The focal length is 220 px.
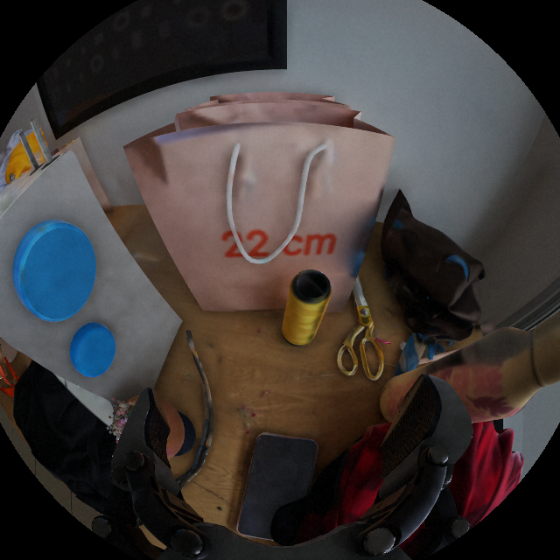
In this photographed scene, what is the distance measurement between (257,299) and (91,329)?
0.710 feet

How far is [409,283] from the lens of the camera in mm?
320

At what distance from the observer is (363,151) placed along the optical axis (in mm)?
152

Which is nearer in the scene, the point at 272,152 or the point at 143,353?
the point at 272,152

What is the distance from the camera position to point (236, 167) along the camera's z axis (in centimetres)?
15.8

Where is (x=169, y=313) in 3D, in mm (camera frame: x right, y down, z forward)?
(-154, 47, 272)

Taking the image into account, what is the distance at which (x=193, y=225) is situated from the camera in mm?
199

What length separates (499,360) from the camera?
0.088 m

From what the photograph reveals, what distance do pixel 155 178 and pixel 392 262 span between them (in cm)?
37.0

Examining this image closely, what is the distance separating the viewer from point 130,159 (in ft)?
0.442

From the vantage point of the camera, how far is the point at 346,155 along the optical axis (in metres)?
0.155

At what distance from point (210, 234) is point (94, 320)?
0.473 feet

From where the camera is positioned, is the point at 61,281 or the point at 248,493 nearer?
the point at 61,281

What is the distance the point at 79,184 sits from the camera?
99 mm

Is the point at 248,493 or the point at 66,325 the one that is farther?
the point at 248,493

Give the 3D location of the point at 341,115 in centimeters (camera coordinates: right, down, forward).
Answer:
(7.2, -19.2, 19.6)

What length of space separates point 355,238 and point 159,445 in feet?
0.798
